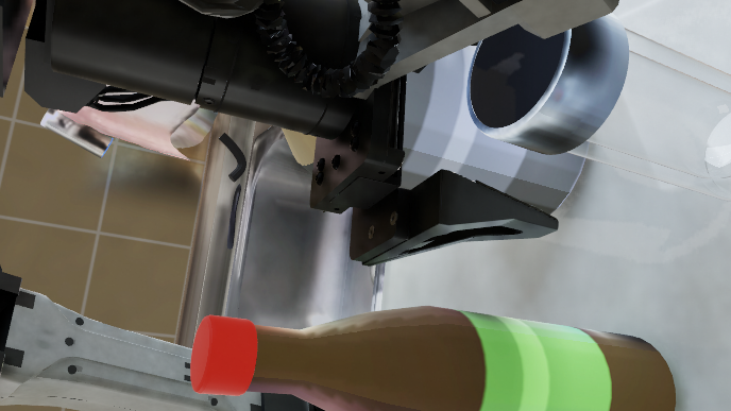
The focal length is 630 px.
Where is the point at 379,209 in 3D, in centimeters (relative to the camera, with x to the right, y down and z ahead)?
(0.6, 0.2, 24.9)

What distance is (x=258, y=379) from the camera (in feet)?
0.850

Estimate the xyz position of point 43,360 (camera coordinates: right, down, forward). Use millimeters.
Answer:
(-195, 94, 383)

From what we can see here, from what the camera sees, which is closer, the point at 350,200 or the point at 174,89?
the point at 174,89

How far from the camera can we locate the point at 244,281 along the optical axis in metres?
1.121

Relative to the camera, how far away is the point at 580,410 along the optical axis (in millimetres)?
312

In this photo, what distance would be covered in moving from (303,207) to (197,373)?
92.1 centimetres

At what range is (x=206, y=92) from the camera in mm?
225

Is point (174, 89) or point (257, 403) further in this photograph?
point (257, 403)

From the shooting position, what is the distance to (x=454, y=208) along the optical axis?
0.219 m

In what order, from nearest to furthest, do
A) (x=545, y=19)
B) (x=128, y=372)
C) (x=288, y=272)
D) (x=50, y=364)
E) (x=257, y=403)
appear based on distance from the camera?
(x=545, y=19) → (x=50, y=364) → (x=128, y=372) → (x=257, y=403) → (x=288, y=272)

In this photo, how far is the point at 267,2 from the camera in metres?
0.194

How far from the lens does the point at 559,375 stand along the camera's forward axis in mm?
307

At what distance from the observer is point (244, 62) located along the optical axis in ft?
0.717

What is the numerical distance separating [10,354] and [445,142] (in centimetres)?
28.8

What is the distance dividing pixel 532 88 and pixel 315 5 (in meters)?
0.092

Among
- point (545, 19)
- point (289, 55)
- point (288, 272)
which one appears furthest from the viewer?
point (288, 272)

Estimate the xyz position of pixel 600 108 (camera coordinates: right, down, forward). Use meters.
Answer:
(0.094, -0.038, 0.252)

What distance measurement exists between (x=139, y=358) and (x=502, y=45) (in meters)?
0.319

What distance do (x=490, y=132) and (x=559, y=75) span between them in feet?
0.135

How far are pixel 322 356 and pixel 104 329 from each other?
0.224 metres

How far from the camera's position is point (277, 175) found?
116.3 centimetres

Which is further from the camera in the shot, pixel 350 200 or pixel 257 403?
pixel 257 403
